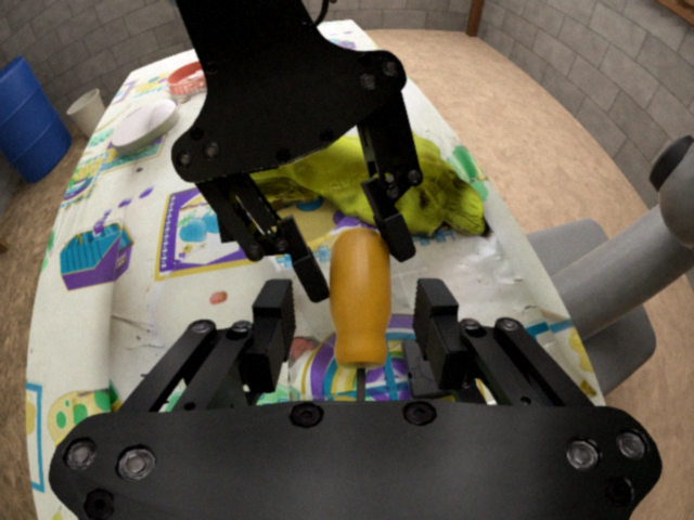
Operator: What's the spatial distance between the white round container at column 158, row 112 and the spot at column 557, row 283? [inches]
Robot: 33.6 in.
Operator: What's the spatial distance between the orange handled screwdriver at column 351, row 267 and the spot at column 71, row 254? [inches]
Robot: 16.4 in.
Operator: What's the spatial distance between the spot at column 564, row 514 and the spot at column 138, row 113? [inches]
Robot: 24.5 in.
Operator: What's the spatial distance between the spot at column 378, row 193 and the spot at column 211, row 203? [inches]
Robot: 2.4 in.
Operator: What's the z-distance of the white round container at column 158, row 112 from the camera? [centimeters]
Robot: 40.1 cm.
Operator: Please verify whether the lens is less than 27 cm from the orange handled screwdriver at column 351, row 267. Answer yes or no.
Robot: Yes.
